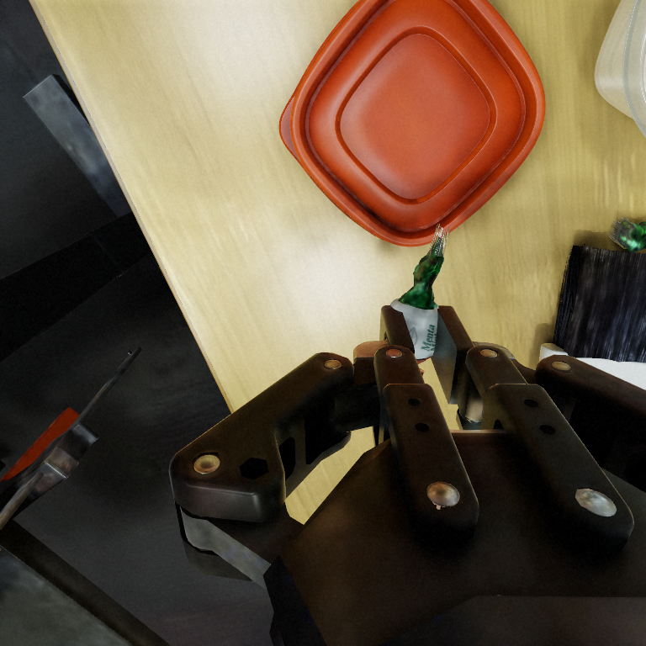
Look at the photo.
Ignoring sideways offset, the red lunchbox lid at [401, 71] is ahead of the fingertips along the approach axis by 0.09 meters.
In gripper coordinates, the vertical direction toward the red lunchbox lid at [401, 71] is up.
